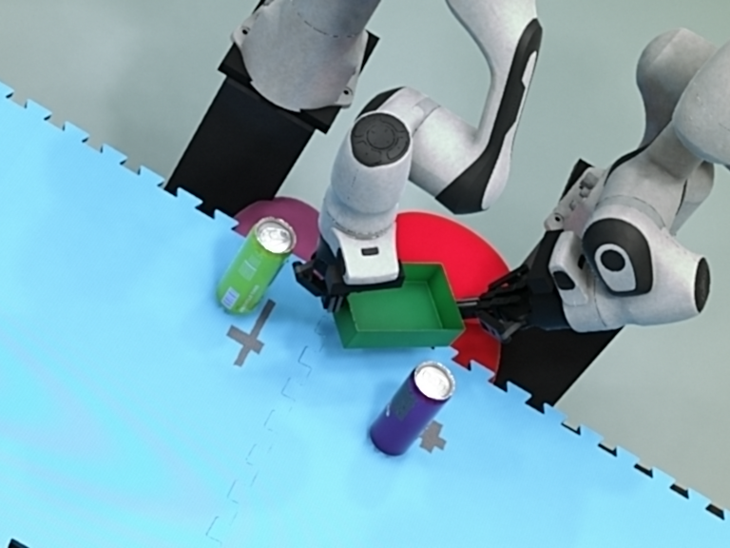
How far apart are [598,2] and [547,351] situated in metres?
1.198

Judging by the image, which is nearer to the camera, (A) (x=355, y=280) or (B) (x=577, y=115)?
(A) (x=355, y=280)

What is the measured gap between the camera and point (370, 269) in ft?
8.411

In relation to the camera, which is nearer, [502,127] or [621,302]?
[502,127]

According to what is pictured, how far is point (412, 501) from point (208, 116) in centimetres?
61.8

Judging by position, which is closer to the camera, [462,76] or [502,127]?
[502,127]

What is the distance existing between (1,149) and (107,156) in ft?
0.470

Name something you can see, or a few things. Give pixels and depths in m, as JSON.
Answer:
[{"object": "purple can", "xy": [431, 376], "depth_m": 2.691}, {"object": "green can", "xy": [250, 285], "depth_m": 2.755}]

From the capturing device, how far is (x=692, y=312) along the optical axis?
8.761 ft

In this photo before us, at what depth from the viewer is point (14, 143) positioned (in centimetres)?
282.8

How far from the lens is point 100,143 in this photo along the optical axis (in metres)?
3.427

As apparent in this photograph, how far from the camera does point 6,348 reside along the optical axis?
8.667 ft

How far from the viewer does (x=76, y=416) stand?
262.7cm

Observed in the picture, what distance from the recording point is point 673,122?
2521 millimetres

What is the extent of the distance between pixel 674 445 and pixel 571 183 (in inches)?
25.40

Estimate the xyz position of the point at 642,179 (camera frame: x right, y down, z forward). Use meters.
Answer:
(0.340, -0.116, 2.682)

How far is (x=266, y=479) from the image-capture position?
2684 millimetres

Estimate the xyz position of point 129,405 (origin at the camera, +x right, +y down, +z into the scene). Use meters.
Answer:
(-0.286, 0.160, 2.666)
